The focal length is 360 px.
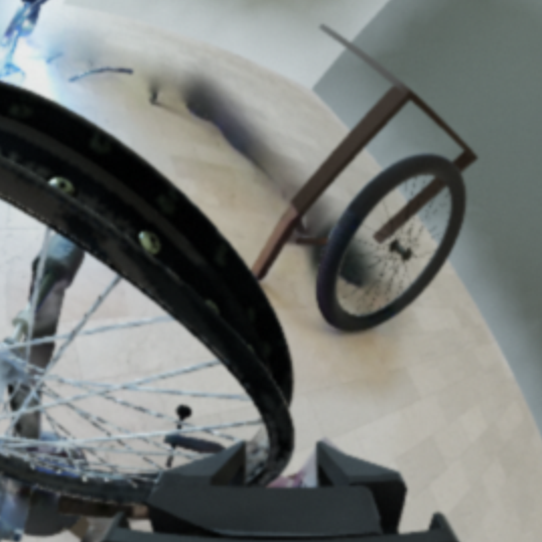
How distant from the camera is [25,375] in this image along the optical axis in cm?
21.6

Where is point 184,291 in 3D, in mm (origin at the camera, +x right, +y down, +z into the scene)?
(-23, 5, 97)

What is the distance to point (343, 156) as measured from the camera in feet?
4.397

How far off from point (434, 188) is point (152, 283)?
1.929 meters

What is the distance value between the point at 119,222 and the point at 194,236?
0.029m

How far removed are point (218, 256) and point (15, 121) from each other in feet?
0.292

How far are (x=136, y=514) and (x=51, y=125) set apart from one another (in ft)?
1.450

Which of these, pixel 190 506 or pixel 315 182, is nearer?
pixel 190 506

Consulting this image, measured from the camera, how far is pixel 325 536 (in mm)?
73

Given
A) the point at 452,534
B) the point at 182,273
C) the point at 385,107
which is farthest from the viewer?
the point at 385,107

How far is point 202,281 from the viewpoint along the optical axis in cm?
13.2

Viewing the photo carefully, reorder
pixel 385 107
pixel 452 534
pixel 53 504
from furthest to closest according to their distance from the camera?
pixel 385 107 > pixel 53 504 > pixel 452 534

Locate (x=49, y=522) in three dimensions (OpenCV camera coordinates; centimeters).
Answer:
(-36.0, 37.2, 39.4)

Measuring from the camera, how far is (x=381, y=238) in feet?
6.536

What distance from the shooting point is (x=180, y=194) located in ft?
0.380

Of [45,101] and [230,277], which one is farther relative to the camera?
[230,277]

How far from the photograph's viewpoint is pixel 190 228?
12.5 cm

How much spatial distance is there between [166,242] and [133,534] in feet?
0.302

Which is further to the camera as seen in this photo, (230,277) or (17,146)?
(230,277)

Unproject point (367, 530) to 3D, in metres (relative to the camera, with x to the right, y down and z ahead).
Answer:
(0.025, 0.066, 0.074)

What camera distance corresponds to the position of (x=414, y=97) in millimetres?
1159

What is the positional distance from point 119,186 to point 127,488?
33.9 cm

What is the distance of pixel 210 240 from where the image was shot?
0.423ft
